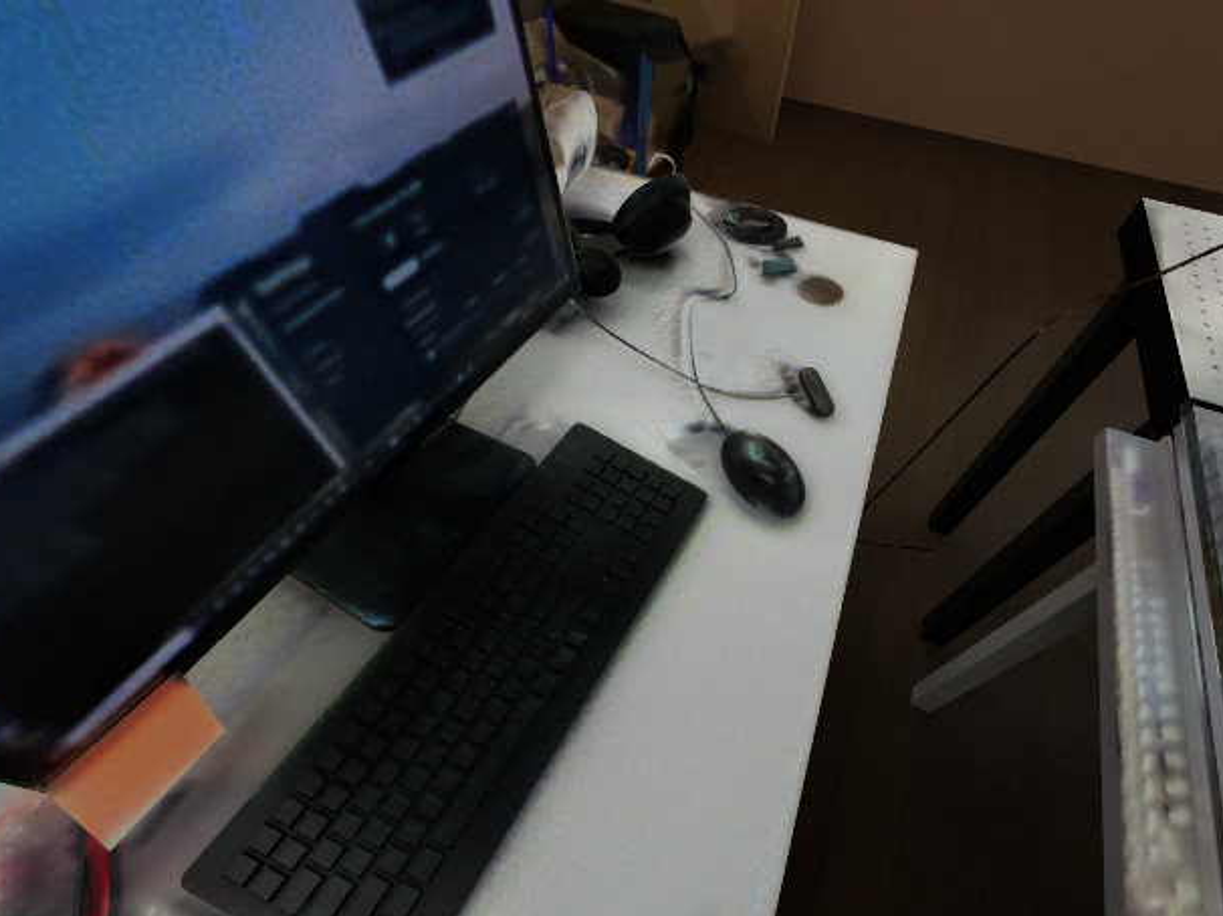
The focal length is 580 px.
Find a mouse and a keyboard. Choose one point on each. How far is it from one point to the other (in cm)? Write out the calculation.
Mouse: pixel (767, 481), depth ~ 53.5 cm
Keyboard: pixel (392, 816), depth ~ 38.8 cm
Difference in the image plane ~ 36.0 cm
Depth difference = 53.5 - 38.8 = 14.7 cm
Distance = sqrt(difference in the image plane**2 + depth difference**2) = sqrt(36.0**2 + 14.7**2) = 38.9 cm
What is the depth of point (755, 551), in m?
0.534
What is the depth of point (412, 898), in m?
0.366
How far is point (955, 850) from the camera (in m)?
1.016
